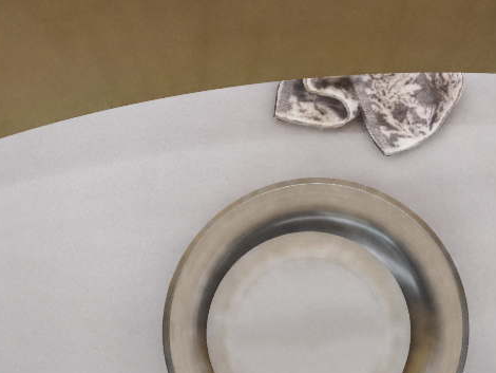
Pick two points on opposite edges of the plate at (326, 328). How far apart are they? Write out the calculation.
Physical size ≈ 22.4 cm
Edge pixels: (211, 363), (405, 297)
Size in the image = √((405 - 211)² + (363 - 297)²) = 205 px
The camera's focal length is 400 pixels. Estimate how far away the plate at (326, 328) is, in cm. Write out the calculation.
Distance from the camera = focal length × physical size / size in the image = 400 × 22.4 / 205 = 43.7 cm
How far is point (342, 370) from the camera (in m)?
0.394
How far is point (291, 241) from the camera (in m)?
0.440
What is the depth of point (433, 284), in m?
0.403
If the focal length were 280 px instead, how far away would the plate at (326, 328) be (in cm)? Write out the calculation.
Distance from the camera = focal length × physical size / size in the image = 280 × 22.4 / 205 = 30.6 cm
